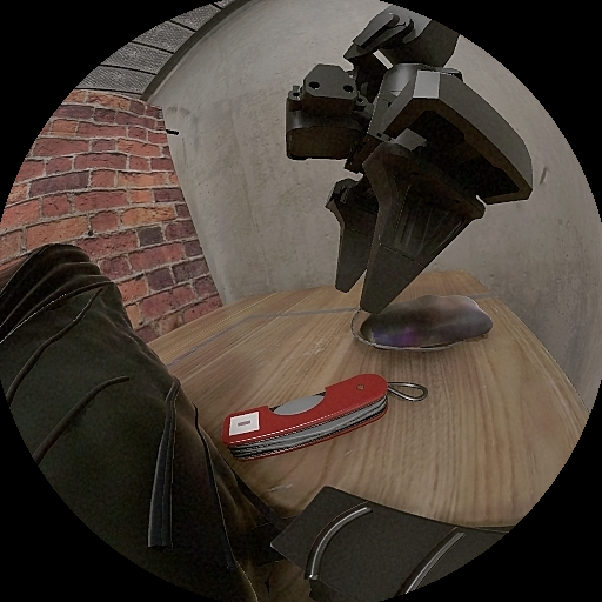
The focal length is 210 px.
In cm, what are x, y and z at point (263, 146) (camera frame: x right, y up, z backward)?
(-12.1, 50.3, -56.4)

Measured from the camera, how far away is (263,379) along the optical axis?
0.21 meters

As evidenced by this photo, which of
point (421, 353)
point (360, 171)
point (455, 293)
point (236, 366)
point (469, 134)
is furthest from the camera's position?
point (455, 293)

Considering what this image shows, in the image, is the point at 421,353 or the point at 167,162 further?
the point at 167,162

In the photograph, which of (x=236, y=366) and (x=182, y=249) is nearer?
(x=236, y=366)

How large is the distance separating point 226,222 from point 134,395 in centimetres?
77.3

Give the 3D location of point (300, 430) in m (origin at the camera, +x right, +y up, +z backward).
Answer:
(0.000, -0.076, -0.110)

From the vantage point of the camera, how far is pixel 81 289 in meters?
0.08

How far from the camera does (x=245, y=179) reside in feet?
2.08

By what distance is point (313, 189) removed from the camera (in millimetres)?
544

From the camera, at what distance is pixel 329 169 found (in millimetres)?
504

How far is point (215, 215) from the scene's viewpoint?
2.441 ft

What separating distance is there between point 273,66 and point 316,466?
3.297 ft

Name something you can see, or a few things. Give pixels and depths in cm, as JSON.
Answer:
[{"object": "red knife", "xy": [282, 434], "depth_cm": 10.8}]

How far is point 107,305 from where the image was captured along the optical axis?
10.9 cm

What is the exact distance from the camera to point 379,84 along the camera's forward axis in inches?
4.53

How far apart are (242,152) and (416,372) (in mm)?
794

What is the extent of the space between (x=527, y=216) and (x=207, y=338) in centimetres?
80.6
